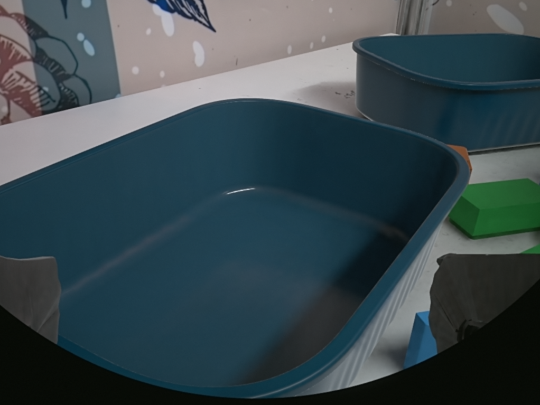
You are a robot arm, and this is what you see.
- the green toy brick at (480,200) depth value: 366 mm.
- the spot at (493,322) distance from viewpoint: 17 mm.
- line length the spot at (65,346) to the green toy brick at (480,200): 278 mm.
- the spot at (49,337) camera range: 90 mm.
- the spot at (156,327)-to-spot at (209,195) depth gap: 107 mm.
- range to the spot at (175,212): 350 mm.
